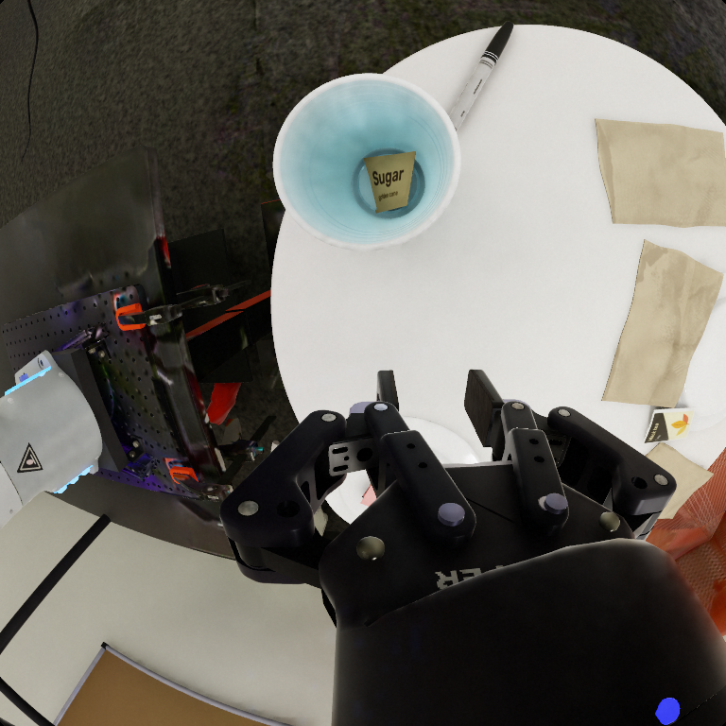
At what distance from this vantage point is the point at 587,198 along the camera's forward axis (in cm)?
23.2

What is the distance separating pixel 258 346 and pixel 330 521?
85.6 cm

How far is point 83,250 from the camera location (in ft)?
1.109

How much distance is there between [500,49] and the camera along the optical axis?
187 millimetres

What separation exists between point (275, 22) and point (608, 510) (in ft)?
4.377

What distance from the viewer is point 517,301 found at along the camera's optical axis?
0.279m

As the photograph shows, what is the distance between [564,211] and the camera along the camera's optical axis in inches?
9.51

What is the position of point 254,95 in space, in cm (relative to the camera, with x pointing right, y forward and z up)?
(-33.4, 83.0, 82.8)

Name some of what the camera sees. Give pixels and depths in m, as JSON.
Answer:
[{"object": "brown napkin", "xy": [689, 188], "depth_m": 0.196}, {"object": "blue cup", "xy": [321, 157], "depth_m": 0.201}]

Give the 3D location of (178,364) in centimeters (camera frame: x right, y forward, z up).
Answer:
(-21.5, 37.1, -0.2)

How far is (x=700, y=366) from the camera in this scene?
0.244m

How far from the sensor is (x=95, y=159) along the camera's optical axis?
97.7 cm

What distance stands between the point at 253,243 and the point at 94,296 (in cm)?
73.6

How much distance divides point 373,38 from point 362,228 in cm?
99.0

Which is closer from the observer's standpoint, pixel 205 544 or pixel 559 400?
pixel 559 400

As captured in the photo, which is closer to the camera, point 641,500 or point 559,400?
point 641,500

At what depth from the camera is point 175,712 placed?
24.25 inches

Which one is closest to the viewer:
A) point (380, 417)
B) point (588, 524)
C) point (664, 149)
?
point (588, 524)
